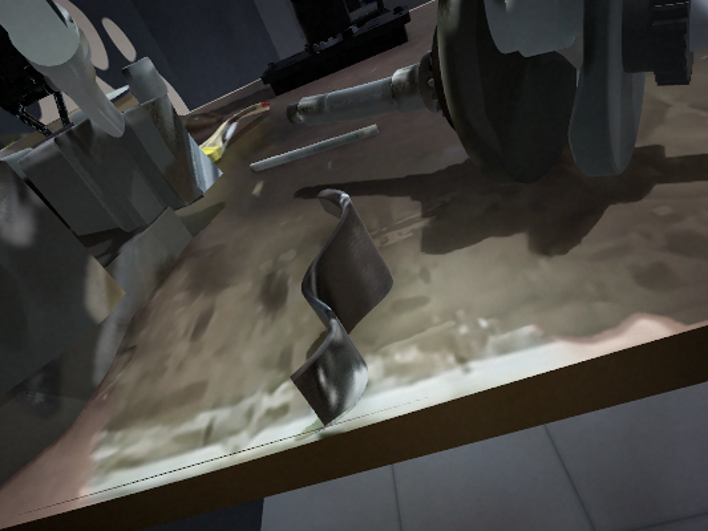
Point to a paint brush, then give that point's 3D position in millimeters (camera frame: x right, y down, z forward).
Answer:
(213, 142), at (-141, -123, 458)

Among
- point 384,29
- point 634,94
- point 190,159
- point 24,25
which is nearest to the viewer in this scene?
point 24,25

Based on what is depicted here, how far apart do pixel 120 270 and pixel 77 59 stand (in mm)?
112

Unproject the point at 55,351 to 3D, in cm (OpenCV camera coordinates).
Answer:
(-12.5, 3.6, 19.0)

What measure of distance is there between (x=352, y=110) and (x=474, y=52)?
0.293 ft

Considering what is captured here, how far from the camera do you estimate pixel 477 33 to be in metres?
0.165

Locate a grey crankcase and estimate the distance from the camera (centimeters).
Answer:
(80, 270), 19.7 centimeters

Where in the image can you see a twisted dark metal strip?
[350, 279]

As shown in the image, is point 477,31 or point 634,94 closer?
point 477,31

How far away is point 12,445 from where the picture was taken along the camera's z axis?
18.7 centimetres

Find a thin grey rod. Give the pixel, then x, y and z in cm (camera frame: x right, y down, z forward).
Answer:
(354,138), at (0.0, -9.4, 34.1)

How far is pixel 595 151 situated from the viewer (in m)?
0.158

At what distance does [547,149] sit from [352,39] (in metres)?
0.418

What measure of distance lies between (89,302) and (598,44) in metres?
0.211

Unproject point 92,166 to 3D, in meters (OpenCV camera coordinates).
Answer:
(-0.155, -0.059, 0.270)

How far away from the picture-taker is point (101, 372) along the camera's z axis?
221 millimetres

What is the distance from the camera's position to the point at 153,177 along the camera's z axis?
29.5 centimetres

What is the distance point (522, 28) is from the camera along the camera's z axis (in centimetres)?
15.4

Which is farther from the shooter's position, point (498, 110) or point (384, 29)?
point (384, 29)

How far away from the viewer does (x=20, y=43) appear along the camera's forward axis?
0.175 metres

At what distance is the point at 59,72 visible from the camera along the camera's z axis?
0.191 meters
